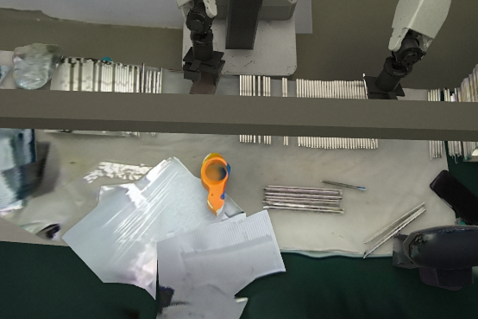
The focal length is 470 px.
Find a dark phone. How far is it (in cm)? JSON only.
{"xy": [456, 188], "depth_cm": 140.3}
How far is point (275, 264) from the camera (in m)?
1.339
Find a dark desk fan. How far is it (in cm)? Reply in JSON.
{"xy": [446, 258], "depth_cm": 115.3}
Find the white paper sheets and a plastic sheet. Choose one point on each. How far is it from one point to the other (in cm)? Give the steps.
White paper sheets: at (190, 282), depth ≈ 131.7 cm
Plastic sheet: at (111, 226), depth ≈ 137.3 cm
Gap across the image ≈ 27.5 cm
Depth gap = 137.3 − 131.7 = 5.6 cm
Straight-line distance = √(gap across the image² + depth gap²) = √(27.5² + 5.6²) = 28.1 cm
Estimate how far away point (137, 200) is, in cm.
139.5
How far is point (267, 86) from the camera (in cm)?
149.8
